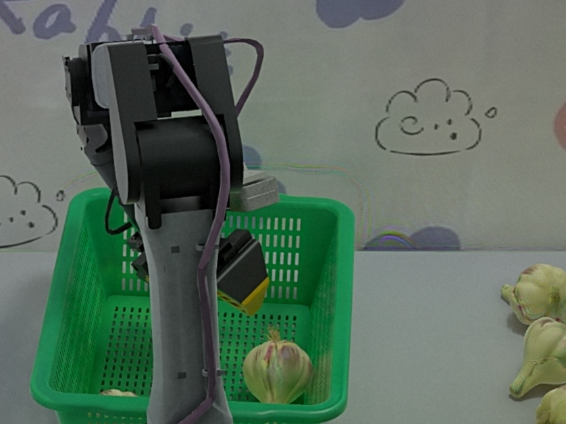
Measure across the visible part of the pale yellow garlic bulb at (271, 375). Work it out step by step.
Real size ≈ 6.1 cm
Edge pixels: (255, 396), (297, 345)
Size in pixels = √((297 - 255)² + (396 - 345)²) = 66 px
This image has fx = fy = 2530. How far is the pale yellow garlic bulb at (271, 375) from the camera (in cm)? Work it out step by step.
Distance from the camera = focal length × real size / size in pixels = 2530 × 6.1 / 66 = 233.8 cm
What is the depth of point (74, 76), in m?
2.159
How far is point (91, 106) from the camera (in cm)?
214.8
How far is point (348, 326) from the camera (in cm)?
223.9
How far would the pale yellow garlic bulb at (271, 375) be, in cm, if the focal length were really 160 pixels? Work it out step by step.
Distance from the camera = focal length × real size / size in pixels = 160 × 6.1 / 66 = 14.8 cm
